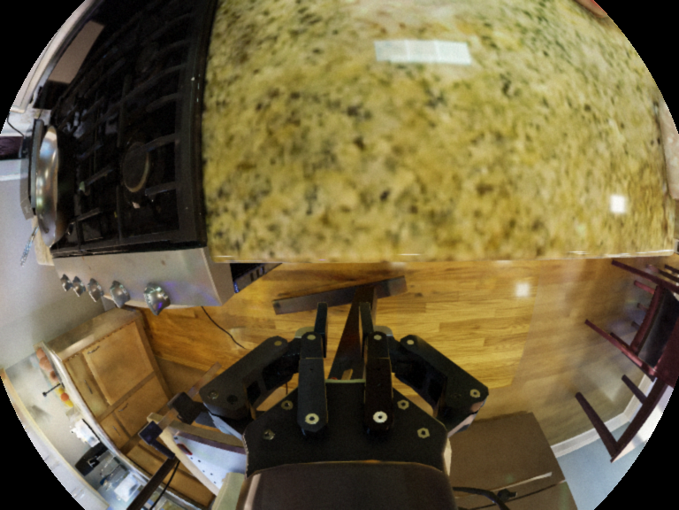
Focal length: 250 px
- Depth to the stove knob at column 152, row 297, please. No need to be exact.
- ~28cm
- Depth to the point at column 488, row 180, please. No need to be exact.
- ~20cm
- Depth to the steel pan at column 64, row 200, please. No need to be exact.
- ~25cm
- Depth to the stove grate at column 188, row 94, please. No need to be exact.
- ~21cm
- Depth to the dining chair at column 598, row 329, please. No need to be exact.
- ~85cm
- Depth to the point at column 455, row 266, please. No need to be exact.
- ~110cm
